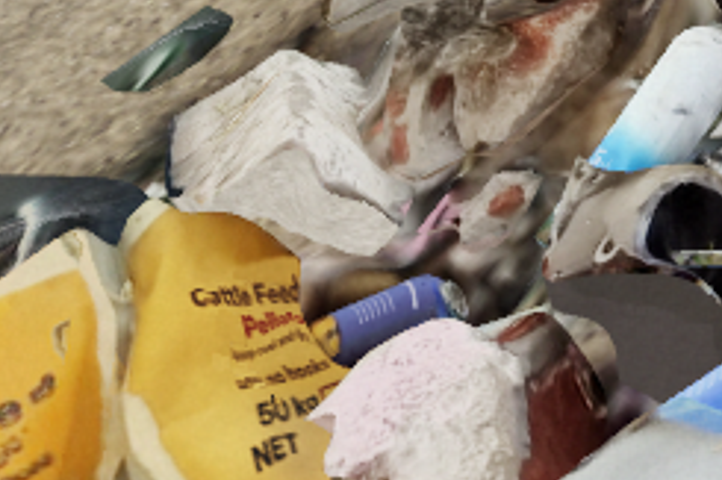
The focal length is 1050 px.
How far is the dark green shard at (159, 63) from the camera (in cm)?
114.5
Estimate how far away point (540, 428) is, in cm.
60.6
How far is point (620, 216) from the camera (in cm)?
59.3
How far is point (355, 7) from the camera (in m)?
1.105
